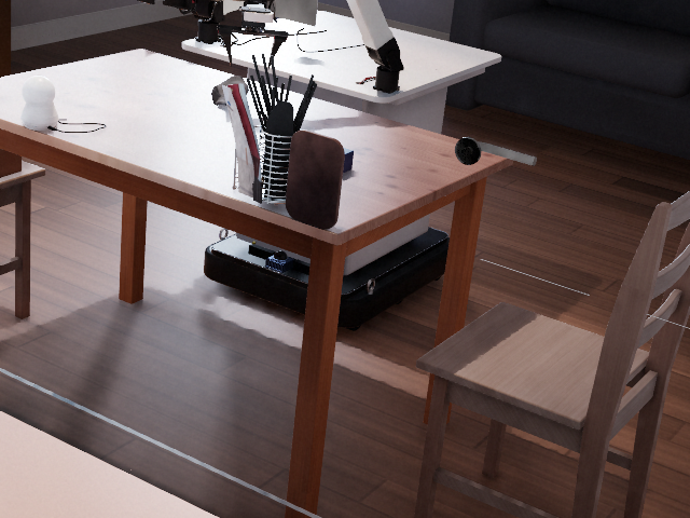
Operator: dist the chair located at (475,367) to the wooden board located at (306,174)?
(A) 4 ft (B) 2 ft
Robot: B
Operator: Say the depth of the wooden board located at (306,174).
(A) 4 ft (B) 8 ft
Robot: B
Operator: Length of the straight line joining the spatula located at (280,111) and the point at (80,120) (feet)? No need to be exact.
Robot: 2 ft
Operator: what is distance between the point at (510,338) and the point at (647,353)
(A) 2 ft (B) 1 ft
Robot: B
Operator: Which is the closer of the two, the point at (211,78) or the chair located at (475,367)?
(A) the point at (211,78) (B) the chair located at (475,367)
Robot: B
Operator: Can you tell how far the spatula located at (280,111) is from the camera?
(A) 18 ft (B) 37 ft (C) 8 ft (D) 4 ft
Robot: C
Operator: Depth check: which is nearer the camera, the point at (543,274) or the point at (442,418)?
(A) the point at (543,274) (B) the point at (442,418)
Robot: B
